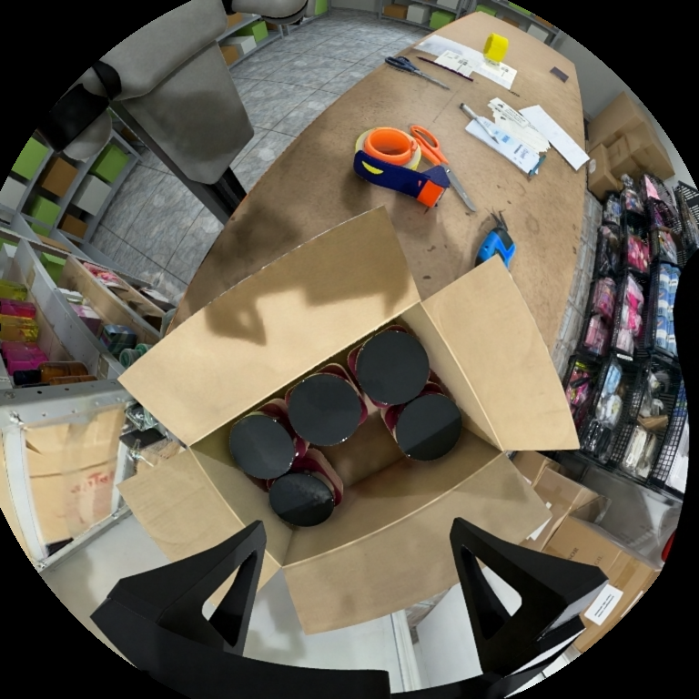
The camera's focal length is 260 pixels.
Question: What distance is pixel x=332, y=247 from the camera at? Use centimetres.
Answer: ~18.2 centimetres.

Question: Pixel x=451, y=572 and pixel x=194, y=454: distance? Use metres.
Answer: ~0.285 metres.

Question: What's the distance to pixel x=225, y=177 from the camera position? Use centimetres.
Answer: ~57.5 centimetres.

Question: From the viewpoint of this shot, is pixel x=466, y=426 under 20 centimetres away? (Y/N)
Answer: N.

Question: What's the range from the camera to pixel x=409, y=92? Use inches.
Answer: ~14.8 inches.

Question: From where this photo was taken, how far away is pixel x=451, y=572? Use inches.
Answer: ~6.8 inches.

